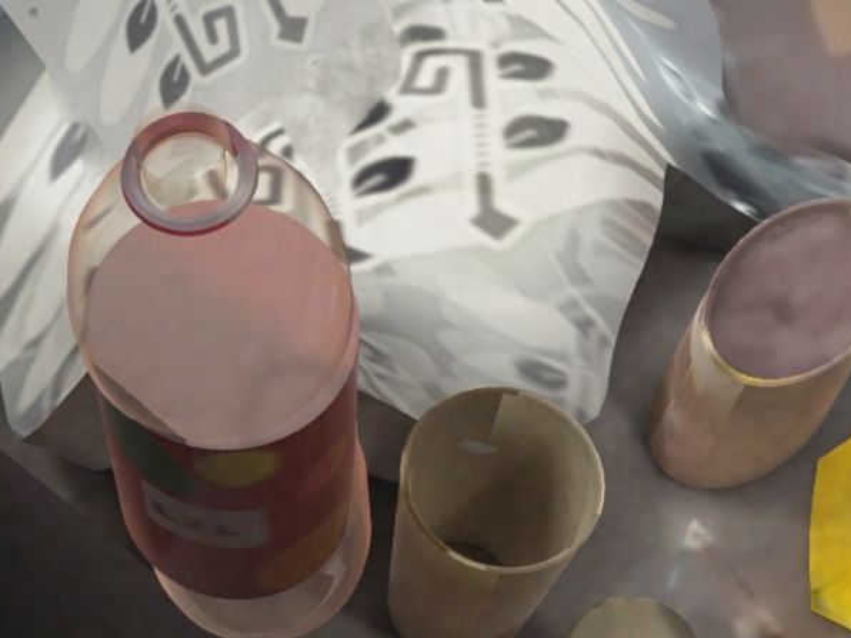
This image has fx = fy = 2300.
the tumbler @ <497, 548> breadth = 0.065 metres
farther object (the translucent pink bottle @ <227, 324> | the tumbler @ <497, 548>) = The tumbler
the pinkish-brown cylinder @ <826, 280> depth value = 0.857 metres
